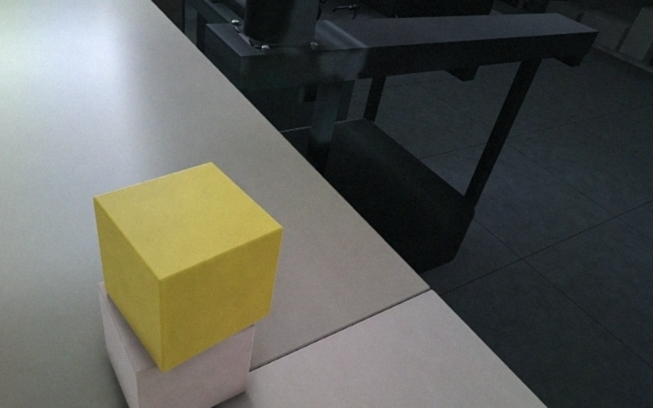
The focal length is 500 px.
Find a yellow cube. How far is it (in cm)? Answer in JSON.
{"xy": [207, 285], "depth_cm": 20.7}
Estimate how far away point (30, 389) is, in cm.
26.7
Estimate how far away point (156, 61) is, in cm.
61.0
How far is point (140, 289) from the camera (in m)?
0.207
